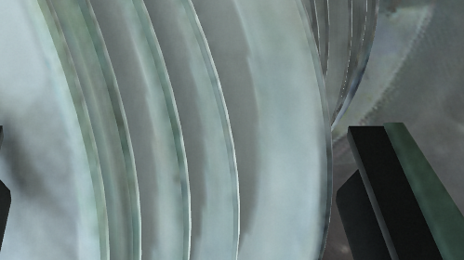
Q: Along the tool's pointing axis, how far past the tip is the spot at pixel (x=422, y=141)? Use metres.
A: Roughly 0.113 m.
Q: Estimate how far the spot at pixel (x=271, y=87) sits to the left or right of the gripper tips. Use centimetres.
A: Approximately 2.4 cm to the right.
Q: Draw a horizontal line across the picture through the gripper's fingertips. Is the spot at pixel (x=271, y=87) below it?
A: No.
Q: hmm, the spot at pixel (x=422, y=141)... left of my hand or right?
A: Right, that's it.
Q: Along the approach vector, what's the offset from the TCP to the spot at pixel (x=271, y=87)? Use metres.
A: Estimated 0.010 m.
